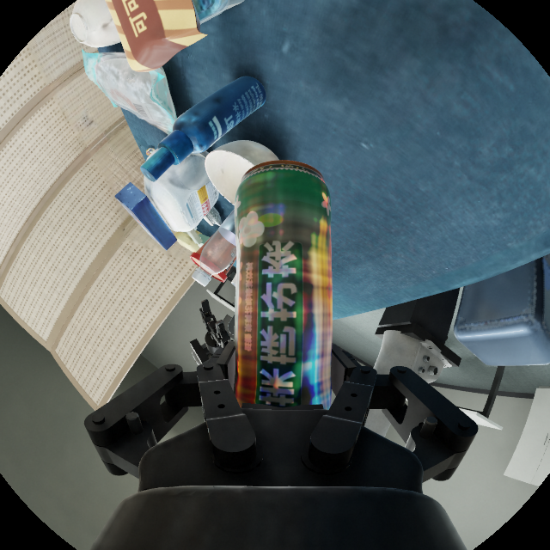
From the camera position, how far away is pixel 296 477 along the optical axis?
4.4 cm

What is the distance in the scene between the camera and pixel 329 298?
128 mm

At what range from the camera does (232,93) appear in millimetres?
168

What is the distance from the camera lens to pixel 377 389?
9.4cm

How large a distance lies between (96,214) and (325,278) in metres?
1.25

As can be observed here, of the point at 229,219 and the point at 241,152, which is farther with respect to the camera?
the point at 229,219

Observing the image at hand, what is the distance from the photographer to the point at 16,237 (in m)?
0.64

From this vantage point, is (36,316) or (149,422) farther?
(36,316)

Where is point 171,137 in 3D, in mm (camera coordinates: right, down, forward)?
(-84, -112, 154)

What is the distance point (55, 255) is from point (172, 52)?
4.062ft

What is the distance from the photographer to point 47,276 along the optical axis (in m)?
0.78

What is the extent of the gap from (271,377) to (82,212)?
1.29m

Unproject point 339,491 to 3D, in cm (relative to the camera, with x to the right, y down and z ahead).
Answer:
(0.9, 2.9, 2.1)

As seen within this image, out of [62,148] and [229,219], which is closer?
[229,219]

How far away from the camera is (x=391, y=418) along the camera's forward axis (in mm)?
88

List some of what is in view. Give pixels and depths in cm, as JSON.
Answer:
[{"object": "tea bottle", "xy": [290, 286], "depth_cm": 11.2}, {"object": "blue spray bottle", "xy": [190, 137], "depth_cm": 16.1}, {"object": "dark blue long box", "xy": [129, 195], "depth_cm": 28.8}]

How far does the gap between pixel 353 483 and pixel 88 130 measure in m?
1.41

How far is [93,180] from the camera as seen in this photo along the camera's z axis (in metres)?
0.89
